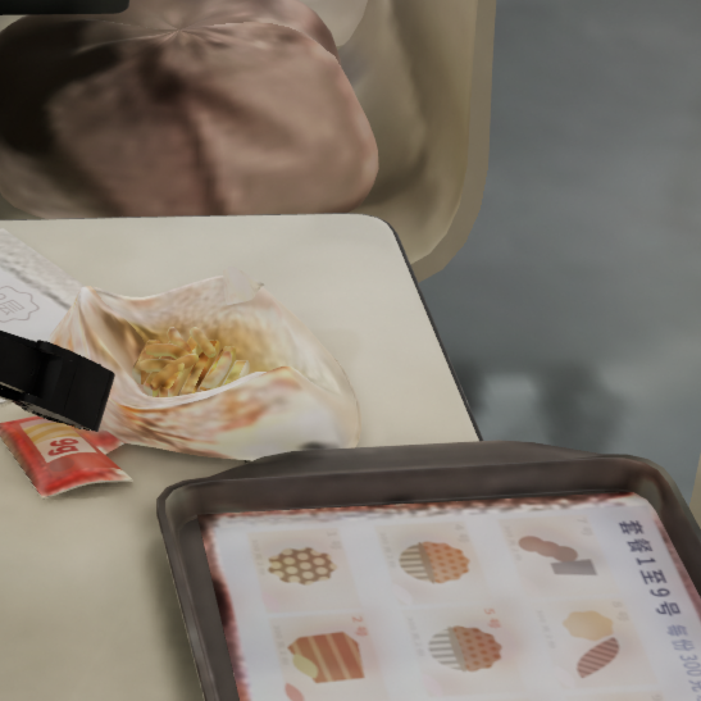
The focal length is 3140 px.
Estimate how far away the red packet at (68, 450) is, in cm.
179.0
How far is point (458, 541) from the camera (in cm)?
171.4
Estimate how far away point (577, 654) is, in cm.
162.2
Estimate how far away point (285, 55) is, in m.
2.74
